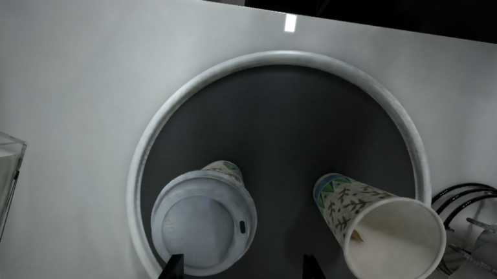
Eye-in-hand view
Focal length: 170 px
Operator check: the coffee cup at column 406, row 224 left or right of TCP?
Confirmed: right.
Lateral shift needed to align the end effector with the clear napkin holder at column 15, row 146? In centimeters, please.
34.3 cm to the left to line up with the clear napkin holder at column 15, row 146.
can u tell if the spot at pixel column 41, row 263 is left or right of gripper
Left, that's it.
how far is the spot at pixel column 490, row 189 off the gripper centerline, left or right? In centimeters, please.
About 38.1 cm to the right, I think.
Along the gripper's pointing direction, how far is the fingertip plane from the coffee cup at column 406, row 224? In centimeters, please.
Close to 4.5 cm.
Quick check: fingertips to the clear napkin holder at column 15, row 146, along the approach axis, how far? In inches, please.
About 5.0 in.
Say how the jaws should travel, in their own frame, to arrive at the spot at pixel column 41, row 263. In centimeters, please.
In the end effector's own frame, reaching the spot at pixel column 41, row 263 takes a move of 35.1 cm to the left, 13.7 cm down and 14.7 cm forward.
